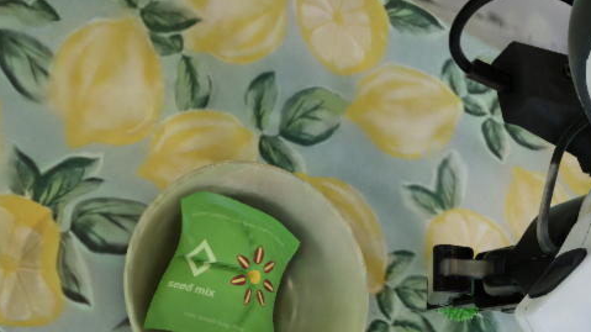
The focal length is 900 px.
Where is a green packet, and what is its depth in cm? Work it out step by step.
Pixel: (220, 284)
Opposite edges: (172, 259), (278, 283)
Span in pixels = √((278 − 172)² + (283 − 259)²) = 109 px
Actual span ≈ 6.7 cm
Distance = focal length × actual span ÷ span in pixels = 900 × 6.7 ÷ 109 = 55.3 cm
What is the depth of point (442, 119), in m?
0.659
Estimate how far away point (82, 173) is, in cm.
53.4
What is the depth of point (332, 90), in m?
0.622
